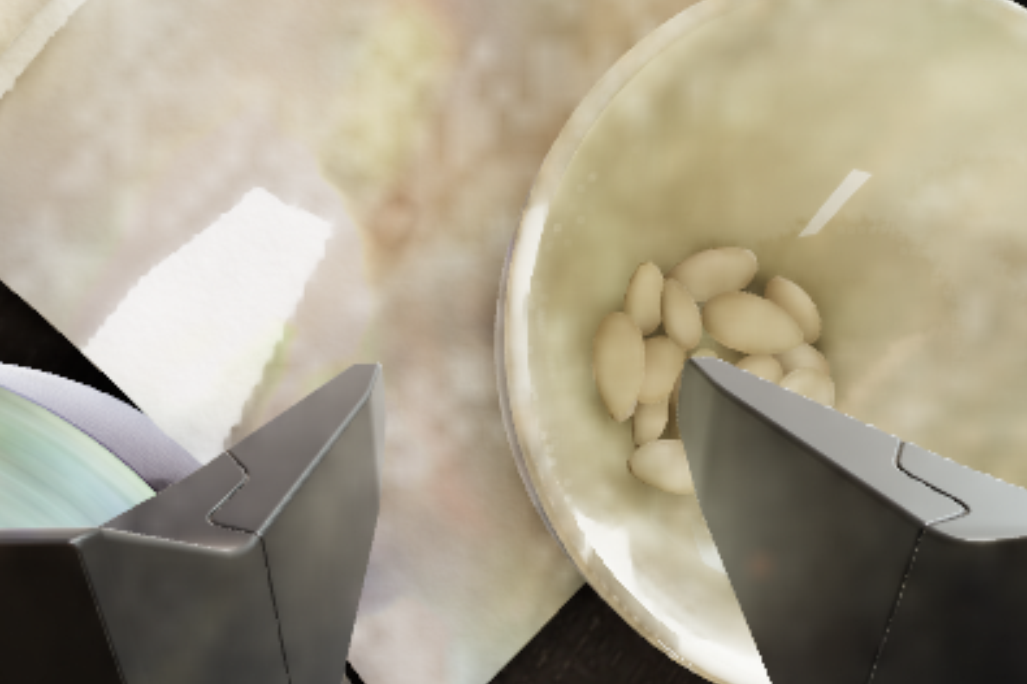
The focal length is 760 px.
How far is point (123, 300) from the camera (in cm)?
16.0
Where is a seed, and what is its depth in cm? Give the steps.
Position in the image: (721, 274)
Edge pixels: (681, 283), (756, 260)
Size in the image = √((756 - 681)² + (283 - 260)²) = 78 px
Actual size ≈ 1.7 cm
Distance from the camera = focal length × actual size / size in the image = 760 × 1.7 / 78 = 16.6 cm
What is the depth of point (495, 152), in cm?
17.1
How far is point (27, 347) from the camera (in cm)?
16.7
